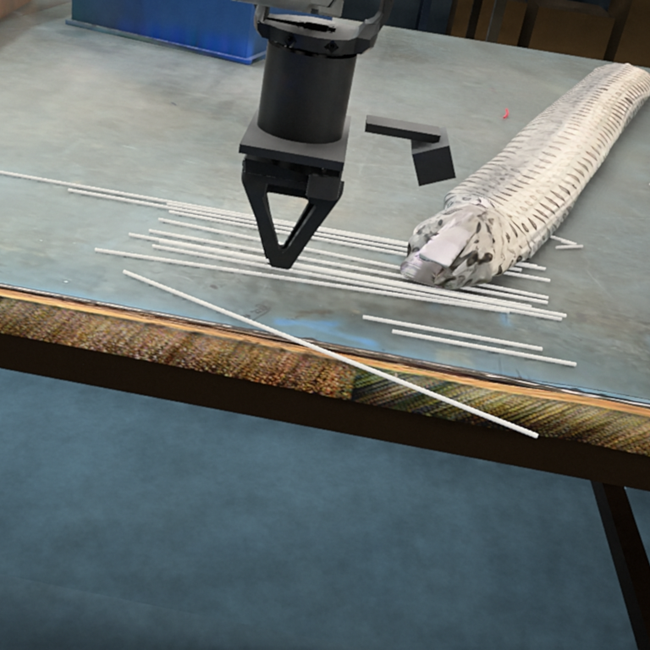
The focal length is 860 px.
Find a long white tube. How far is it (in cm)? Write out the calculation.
Pixel: (399, 380)
Opposite edges: (123, 271), (537, 436)
Size in the image = √((537 − 123)² + (436 − 271)²) = 446 px
Real size ≈ 29.7 cm
Distance = focal length × real size ÷ size in the image = 860 × 29.7 ÷ 446 = 57.3 cm
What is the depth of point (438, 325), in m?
0.604
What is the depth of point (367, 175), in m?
0.863
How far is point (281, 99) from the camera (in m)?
0.534
